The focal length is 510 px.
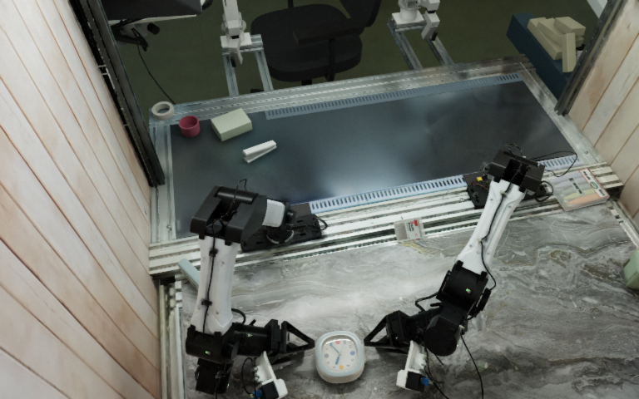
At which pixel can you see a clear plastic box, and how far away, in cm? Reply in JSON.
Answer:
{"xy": [413, 225], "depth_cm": 126.2}

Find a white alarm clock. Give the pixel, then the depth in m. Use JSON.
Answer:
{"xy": [344, 348], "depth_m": 1.046}

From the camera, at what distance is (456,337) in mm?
892

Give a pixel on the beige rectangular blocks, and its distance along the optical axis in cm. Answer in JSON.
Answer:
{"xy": [554, 39], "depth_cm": 171.2}

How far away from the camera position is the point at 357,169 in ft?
4.594

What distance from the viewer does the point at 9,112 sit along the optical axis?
657 millimetres

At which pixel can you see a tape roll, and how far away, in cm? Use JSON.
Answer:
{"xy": [169, 105], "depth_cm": 153.9}

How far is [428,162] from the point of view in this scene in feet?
4.648

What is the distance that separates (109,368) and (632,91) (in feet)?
4.398

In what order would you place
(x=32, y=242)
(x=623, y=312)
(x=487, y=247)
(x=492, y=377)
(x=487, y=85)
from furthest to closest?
(x=487, y=85), (x=623, y=312), (x=492, y=377), (x=487, y=247), (x=32, y=242)

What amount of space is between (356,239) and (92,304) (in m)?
0.655

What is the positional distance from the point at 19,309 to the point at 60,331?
0.109 metres

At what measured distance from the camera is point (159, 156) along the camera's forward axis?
1433 millimetres

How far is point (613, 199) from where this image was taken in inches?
54.92

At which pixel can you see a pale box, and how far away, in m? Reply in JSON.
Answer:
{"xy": [230, 124], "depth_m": 1.463}

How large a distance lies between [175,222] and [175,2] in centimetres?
52.6

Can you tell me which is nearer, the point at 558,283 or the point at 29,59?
the point at 29,59

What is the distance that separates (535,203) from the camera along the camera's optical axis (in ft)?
4.385

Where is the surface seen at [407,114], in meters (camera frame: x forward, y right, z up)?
(1.539, 0.266, 0.258)

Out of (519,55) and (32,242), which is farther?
(519,55)

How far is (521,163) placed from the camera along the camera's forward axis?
97.7cm

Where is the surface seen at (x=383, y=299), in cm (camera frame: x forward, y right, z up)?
(115.6, 14.5, -22.8)
